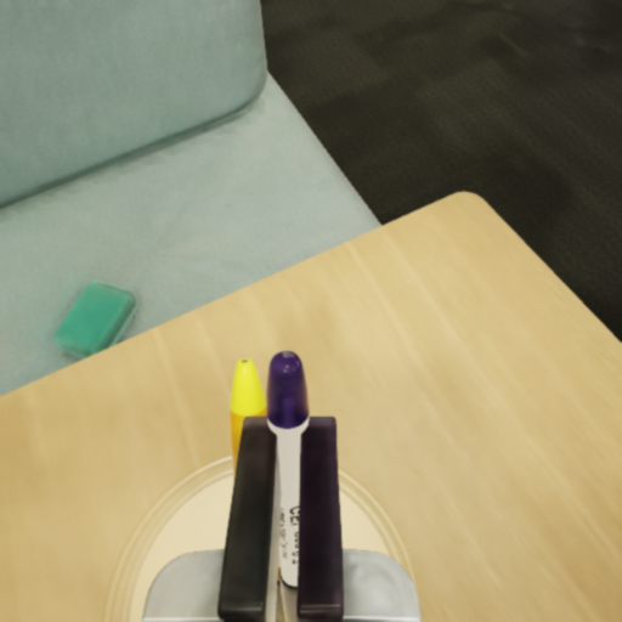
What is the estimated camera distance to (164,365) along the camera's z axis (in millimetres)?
275

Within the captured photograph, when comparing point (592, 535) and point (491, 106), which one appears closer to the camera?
point (592, 535)

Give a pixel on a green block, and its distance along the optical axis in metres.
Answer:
(100, 310), 0.596 metres

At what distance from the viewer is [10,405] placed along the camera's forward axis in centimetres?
26.4

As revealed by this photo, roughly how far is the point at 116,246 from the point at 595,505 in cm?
62.6

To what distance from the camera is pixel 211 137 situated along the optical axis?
77.6 cm

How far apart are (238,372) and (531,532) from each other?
17.1 cm

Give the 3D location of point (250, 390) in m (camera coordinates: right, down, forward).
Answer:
(-0.017, 0.023, 0.145)

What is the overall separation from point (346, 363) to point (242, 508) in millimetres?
190

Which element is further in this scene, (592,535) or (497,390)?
(497,390)

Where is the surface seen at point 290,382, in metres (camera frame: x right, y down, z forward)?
(-0.004, 0.013, 0.088)

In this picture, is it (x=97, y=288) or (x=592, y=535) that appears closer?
(x=592, y=535)

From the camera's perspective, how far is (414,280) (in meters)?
0.300

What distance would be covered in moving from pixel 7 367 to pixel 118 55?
398 millimetres

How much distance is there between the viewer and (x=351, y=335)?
0.925ft

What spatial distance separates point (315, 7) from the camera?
173.7 centimetres

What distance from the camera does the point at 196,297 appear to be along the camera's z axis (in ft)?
2.121

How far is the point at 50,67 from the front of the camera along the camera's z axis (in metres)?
0.573
